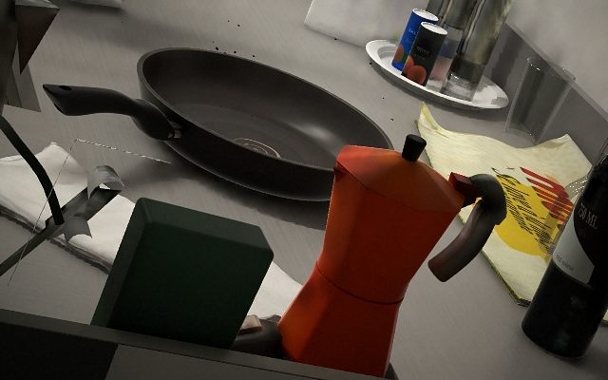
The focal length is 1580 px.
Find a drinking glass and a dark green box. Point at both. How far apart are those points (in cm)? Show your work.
Drinking glass: at (525, 112), depth ≈ 221.1 cm
Dark green box: at (219, 275), depth ≈ 111.5 cm
Offset across the image ≈ 40.7 cm
Depth offset = 221.1 - 111.5 = 109.6 cm
Total distance = √(offset across the image² + depth offset²) = √(40.7² + 109.6²) = 116.9 cm
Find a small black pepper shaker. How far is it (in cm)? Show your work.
Position in the image: (427, 31)
Edge pixels: (411, 48), (436, 58)
Span in pixels = √((436 - 411)² + (58 - 48)²) = 27 px
True span ≈ 4.0 cm
Distance from the camera = focal length · true span / span in pixels = 1580 · 4.0 / 27 = 234.1 cm
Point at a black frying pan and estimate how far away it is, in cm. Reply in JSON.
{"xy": [204, 93], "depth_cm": 192.0}
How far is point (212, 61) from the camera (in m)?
1.925
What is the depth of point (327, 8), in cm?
239.3
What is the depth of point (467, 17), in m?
2.354
